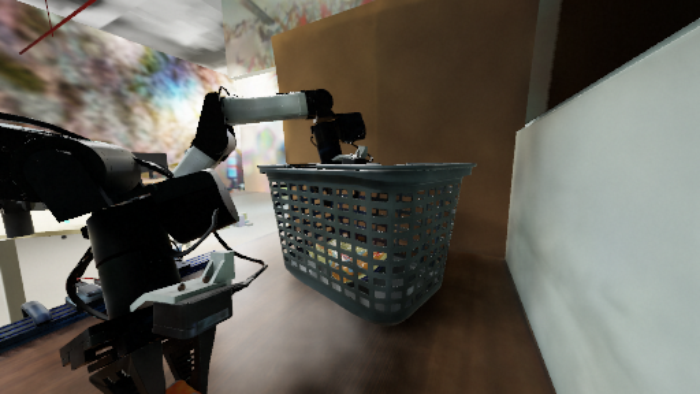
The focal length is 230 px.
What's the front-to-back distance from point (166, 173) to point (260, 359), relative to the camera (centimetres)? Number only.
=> 7.1
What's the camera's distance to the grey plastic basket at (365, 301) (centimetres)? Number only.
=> 42.7
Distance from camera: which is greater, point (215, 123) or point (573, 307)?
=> point (215, 123)
